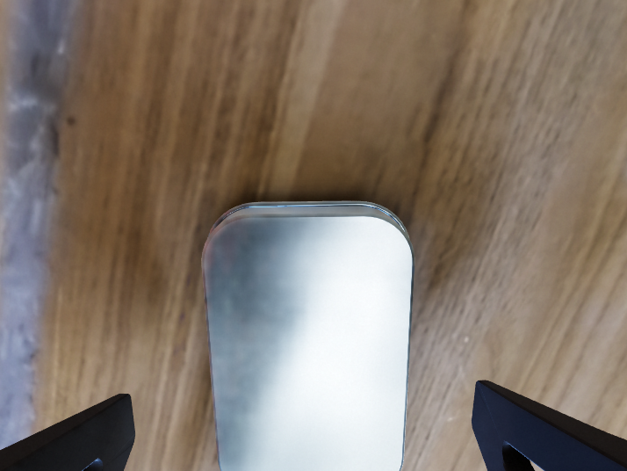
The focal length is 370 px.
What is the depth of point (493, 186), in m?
0.119
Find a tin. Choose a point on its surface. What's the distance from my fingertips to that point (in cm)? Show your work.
Where the fingertips would meet: at (303, 408), depth ≈ 9.6 cm
Tin: at (317, 288), depth ≈ 10.4 cm
Ahead = object depth - fingertip depth = 10.4 - 9.6 = 0.8 cm
Right of the fingertips ≈ 0.4 cm
Down from the fingertips ≈ -3.0 cm
Straight-line distance = sqrt(ahead^2 + right^2 + down^2) = sqrt(0.8^2 + 0.4^2 + (-3.0)^2) = 3.1 cm
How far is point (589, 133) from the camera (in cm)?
11.5
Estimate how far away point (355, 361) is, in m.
0.109
